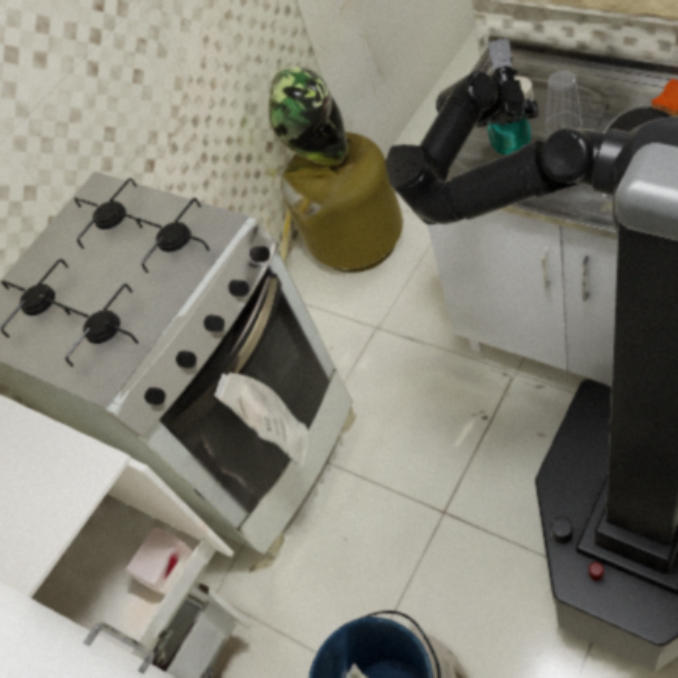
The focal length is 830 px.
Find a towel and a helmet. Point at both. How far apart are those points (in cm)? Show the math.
Towel: pixel (267, 405), depth: about 195.2 cm
Helmet: pixel (308, 123), depth: about 258.2 cm
Gap across the image: about 83.3 cm
Depth gap = 258.2 - 195.2 = 63.0 cm
Straight-line distance = sqrt(gap across the image^2 + depth gap^2) = sqrt(83.3^2 + 63.0^2) = 104.4 cm
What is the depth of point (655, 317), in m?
1.214
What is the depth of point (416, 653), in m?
2.066
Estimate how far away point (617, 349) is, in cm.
132.7
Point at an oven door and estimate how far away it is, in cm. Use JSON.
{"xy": [196, 435], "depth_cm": 190.8}
